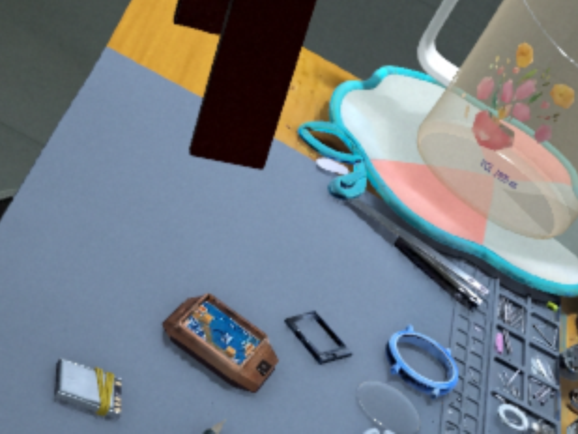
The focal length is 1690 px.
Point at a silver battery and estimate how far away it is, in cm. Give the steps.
Pixel: (81, 380)
Endpoints: (56, 377), (99, 391)
Span in the image = sqrt((99 - 56)^2 + (391 - 377)^2) = 45 px
True span ≈ 2.0 cm
Depth = focal length * true span / span in the image = 1690 * 2.0 / 45 = 75.1 cm
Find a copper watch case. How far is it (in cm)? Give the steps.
Pixel: (247, 367)
Endpoints: (177, 308), (270, 375)
Span in the image = sqrt((270 - 177)^2 + (375 - 308)^2) = 115 px
True span ≈ 5.6 cm
Depth = focal length * true span / span in the image = 1690 * 5.6 / 115 = 82.3 cm
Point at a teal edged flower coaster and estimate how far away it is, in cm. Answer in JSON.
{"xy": [371, 137], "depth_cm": 105.1}
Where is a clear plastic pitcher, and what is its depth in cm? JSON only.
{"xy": [571, 14], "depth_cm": 96.8}
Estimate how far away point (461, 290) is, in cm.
96.1
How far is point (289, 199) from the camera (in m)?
0.96
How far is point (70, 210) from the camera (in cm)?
85.1
